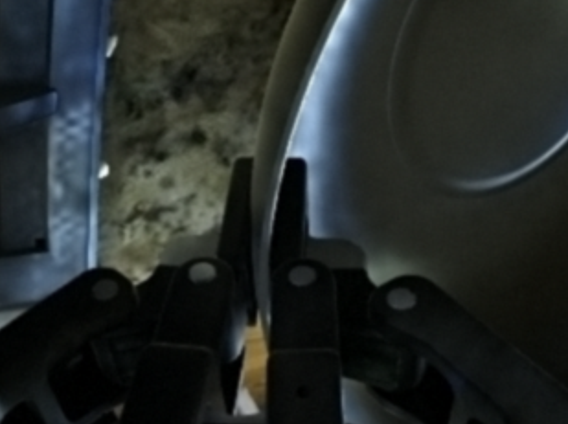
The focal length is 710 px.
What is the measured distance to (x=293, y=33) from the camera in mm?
130

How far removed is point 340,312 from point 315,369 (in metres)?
0.023

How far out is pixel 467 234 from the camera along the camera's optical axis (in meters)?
0.274

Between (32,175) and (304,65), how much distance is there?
87 mm

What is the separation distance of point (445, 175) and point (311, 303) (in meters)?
0.137

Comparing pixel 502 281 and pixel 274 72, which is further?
pixel 502 281

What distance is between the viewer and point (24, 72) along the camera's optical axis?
0.507 ft

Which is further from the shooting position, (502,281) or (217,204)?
(502,281)

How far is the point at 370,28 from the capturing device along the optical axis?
0.196m

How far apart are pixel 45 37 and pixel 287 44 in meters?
0.060

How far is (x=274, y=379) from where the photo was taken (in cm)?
11.0

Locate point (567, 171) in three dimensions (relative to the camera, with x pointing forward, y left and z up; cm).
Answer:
(28.6, -12.1, 1.5)

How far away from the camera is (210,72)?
205mm

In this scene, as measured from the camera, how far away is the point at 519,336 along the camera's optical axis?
0.286 m

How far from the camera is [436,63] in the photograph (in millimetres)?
216

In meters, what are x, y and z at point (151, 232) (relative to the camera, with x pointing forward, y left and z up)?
(0.229, 0.043, -0.007)
